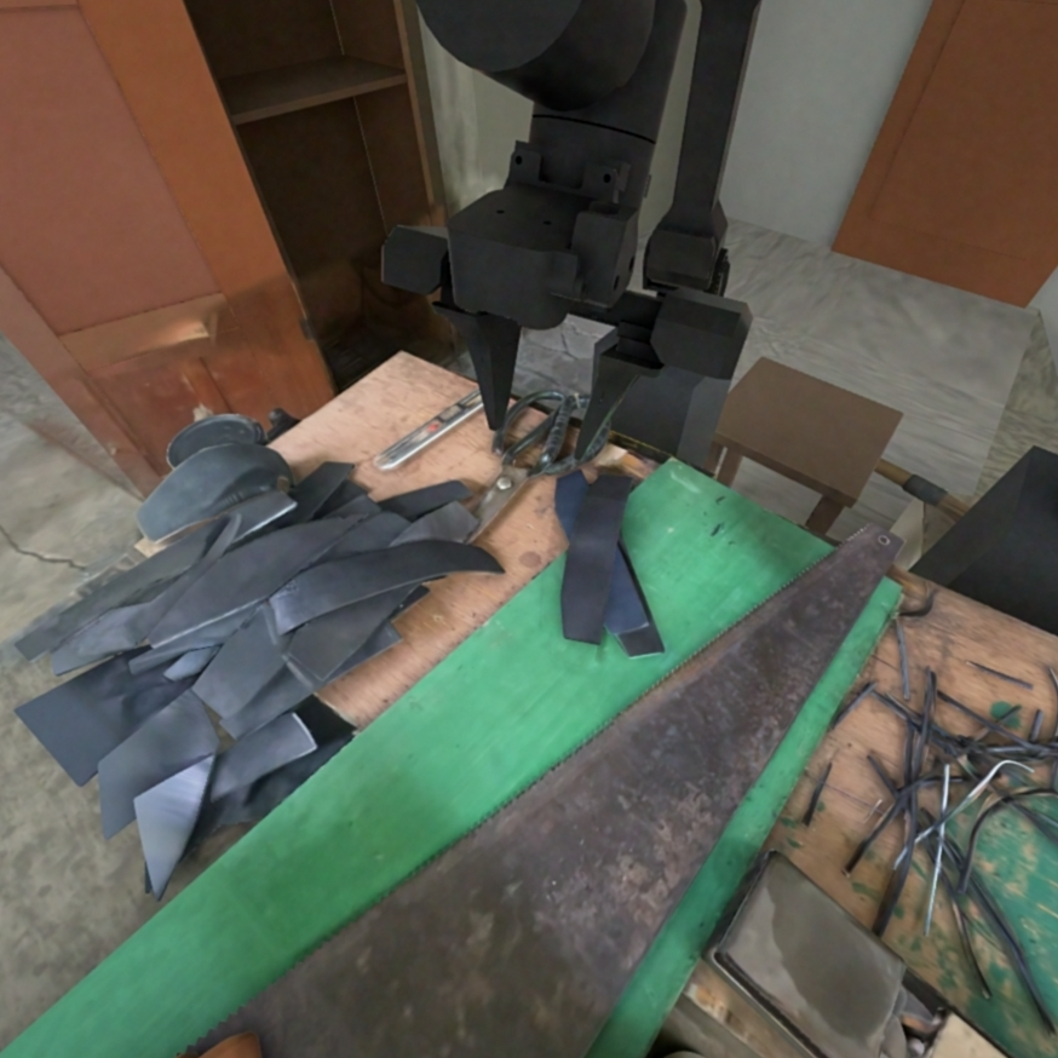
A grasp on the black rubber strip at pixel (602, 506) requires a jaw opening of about 38 mm.
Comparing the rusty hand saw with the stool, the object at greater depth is the stool.
